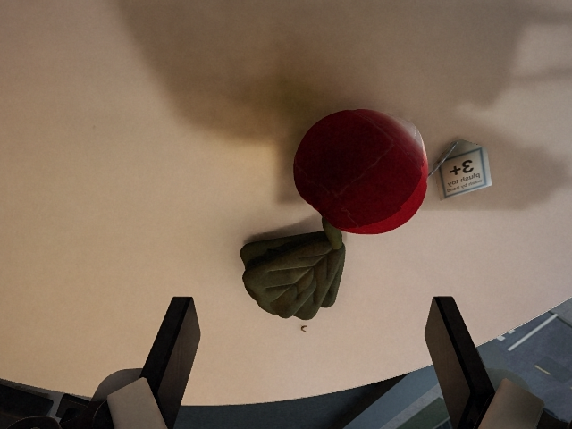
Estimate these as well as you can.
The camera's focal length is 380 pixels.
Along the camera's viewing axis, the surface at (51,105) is 255 millimetres out.
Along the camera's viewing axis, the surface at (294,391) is 390 millimetres out.
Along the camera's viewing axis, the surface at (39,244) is 314 millimetres out.
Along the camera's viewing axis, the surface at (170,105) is 249 millimetres out.
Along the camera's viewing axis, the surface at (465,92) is 231 millimetres out.
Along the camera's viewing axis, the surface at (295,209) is 281 millimetres out.
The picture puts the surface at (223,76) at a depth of 237 millimetres.
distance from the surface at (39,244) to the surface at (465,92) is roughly 332 millimetres
